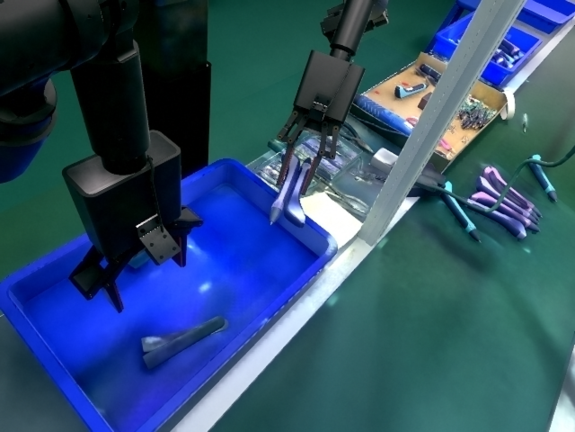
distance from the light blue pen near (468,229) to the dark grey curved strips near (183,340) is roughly 647 mm
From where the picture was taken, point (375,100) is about 1120 mm away.
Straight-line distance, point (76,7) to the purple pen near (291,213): 459 mm.
